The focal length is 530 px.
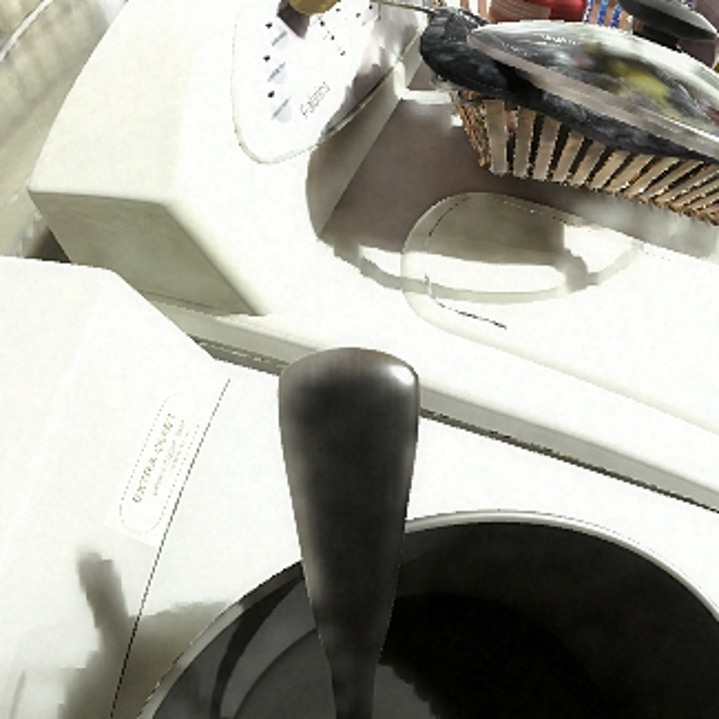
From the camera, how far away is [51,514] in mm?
171

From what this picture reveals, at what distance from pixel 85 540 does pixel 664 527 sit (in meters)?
0.266

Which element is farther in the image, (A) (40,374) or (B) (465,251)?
(B) (465,251)

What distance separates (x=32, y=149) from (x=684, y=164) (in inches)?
23.48

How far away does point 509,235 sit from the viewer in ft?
0.944

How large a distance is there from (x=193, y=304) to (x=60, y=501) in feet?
0.426

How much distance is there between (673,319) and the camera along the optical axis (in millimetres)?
262

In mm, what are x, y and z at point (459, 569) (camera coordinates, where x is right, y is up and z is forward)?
(32, -66, 156)

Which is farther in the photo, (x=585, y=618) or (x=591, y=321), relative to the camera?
(x=591, y=321)

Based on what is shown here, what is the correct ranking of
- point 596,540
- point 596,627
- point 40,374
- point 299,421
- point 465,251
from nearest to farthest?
point 299,421
point 596,540
point 596,627
point 40,374
point 465,251

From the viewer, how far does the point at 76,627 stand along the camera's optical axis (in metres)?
0.172

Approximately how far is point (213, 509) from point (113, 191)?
0.153 meters

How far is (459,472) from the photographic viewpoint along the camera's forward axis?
0.768 ft

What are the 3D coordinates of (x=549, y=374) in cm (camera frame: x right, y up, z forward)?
(9.4, -0.5, 25.2)

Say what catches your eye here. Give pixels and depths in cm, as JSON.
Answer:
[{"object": "glass pot lid", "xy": [702, 102], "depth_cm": 17.3}]

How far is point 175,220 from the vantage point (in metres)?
0.219

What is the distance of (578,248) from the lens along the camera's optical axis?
284mm

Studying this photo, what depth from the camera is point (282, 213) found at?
26.7cm
